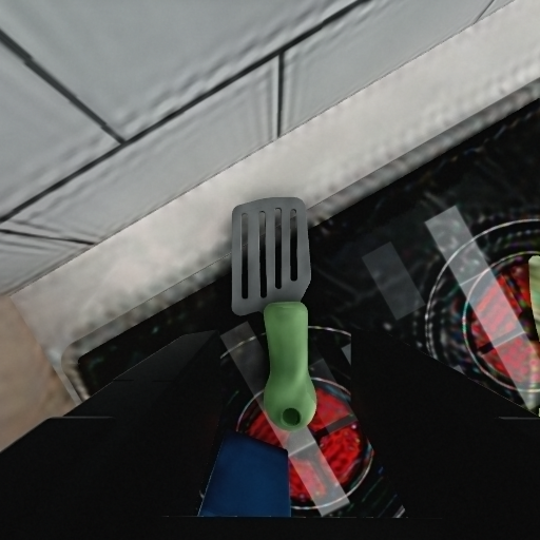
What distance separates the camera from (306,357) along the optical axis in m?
0.08

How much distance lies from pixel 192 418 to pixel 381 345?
0.152ft

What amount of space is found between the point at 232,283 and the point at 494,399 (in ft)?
0.24

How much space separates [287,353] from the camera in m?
0.07

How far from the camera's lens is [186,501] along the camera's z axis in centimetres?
3.6

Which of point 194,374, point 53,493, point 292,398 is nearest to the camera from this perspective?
point 53,493

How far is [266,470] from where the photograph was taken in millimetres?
76

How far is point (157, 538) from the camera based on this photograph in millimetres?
22

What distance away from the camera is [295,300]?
8.0 cm

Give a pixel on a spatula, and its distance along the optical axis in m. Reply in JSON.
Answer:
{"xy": [287, 362], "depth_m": 0.072}

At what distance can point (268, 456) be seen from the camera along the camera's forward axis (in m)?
0.08

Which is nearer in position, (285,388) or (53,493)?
(53,493)

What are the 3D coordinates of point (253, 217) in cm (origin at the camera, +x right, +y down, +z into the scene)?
(-0.7, -2.1, 8.0)

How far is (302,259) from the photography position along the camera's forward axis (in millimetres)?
80

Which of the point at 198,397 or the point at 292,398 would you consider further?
the point at 292,398

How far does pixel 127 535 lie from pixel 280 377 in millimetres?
56

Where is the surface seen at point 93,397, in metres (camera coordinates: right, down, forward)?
(-0.028, 0.020, 0.031)
